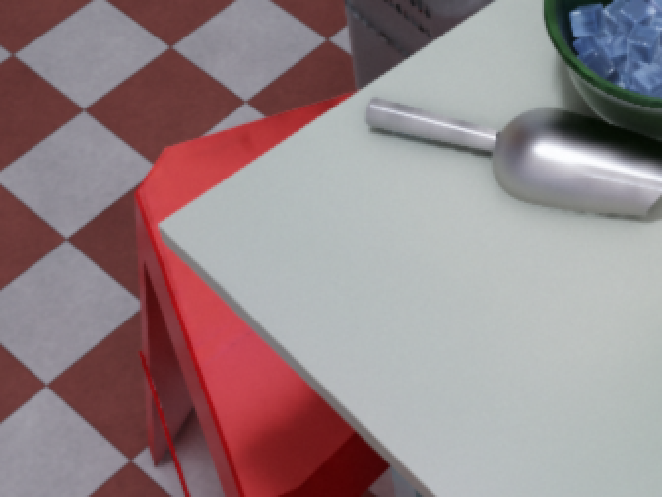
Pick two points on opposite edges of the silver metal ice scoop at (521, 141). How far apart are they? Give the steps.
True span ≈ 5.7 cm
Edges: (511, 196), (528, 110)
Span in the image = √((528 − 511)² + (196 − 110)²) = 88 px
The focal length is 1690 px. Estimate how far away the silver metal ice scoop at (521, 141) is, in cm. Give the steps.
Depth = focal length × true span ÷ span in the image = 1690 × 5.7 ÷ 88 = 109.5 cm
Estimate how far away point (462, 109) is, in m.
1.123
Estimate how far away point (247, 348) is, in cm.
133.6
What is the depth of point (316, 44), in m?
2.172
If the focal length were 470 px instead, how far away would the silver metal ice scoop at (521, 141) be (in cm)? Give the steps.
Depth = focal length × true span ÷ span in the image = 470 × 5.7 ÷ 88 = 30.4 cm
